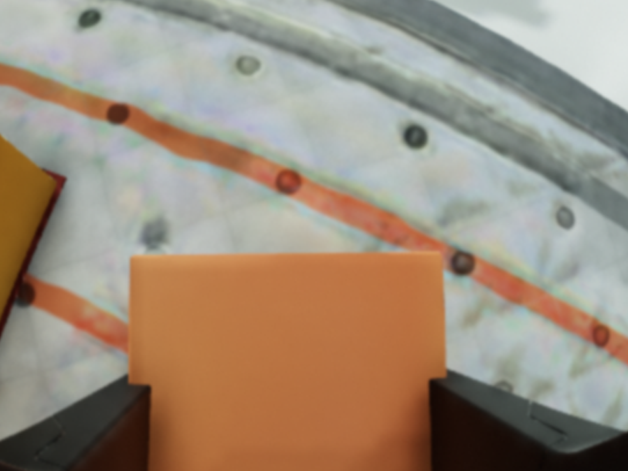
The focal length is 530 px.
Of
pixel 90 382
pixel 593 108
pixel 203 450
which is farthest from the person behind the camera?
pixel 593 108

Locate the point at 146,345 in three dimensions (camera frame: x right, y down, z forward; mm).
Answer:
(-29, 20, 89)

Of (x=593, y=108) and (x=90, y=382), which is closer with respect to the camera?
(x=90, y=382)

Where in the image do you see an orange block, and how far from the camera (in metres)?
[306, 398], 0.090 metres

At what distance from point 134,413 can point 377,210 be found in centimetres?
11.4

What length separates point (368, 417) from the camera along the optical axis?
0.299ft

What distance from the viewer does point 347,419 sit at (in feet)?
0.30

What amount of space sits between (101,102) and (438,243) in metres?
0.13

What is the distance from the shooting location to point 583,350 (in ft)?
0.57

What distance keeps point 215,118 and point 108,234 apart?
54mm

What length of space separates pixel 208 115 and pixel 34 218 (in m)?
0.07

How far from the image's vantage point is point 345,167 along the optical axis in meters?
0.18

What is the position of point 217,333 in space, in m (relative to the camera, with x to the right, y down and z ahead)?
(-0.017, 0.017, 0.091)

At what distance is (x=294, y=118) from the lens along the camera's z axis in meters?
0.18

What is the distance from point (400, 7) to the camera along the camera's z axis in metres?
0.19

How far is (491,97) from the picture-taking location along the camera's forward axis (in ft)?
0.62

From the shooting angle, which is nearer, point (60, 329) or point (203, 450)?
point (203, 450)

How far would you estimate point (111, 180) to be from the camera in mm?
166
